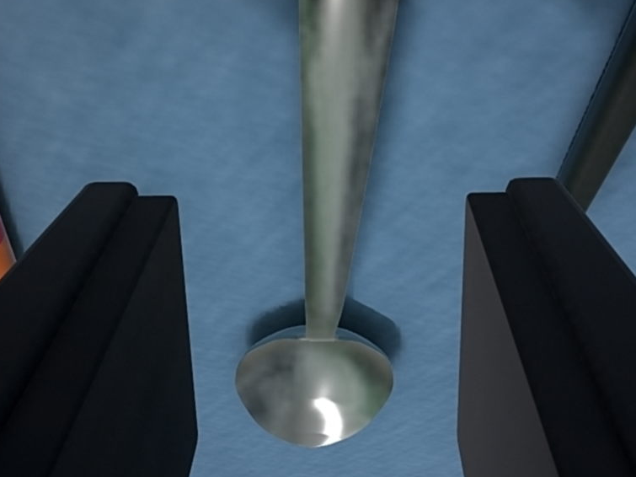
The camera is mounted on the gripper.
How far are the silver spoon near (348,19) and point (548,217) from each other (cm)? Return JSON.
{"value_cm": 2.4}
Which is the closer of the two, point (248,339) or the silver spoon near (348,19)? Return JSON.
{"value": "silver spoon near (348,19)"}
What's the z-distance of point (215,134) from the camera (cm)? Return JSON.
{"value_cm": 11.0}
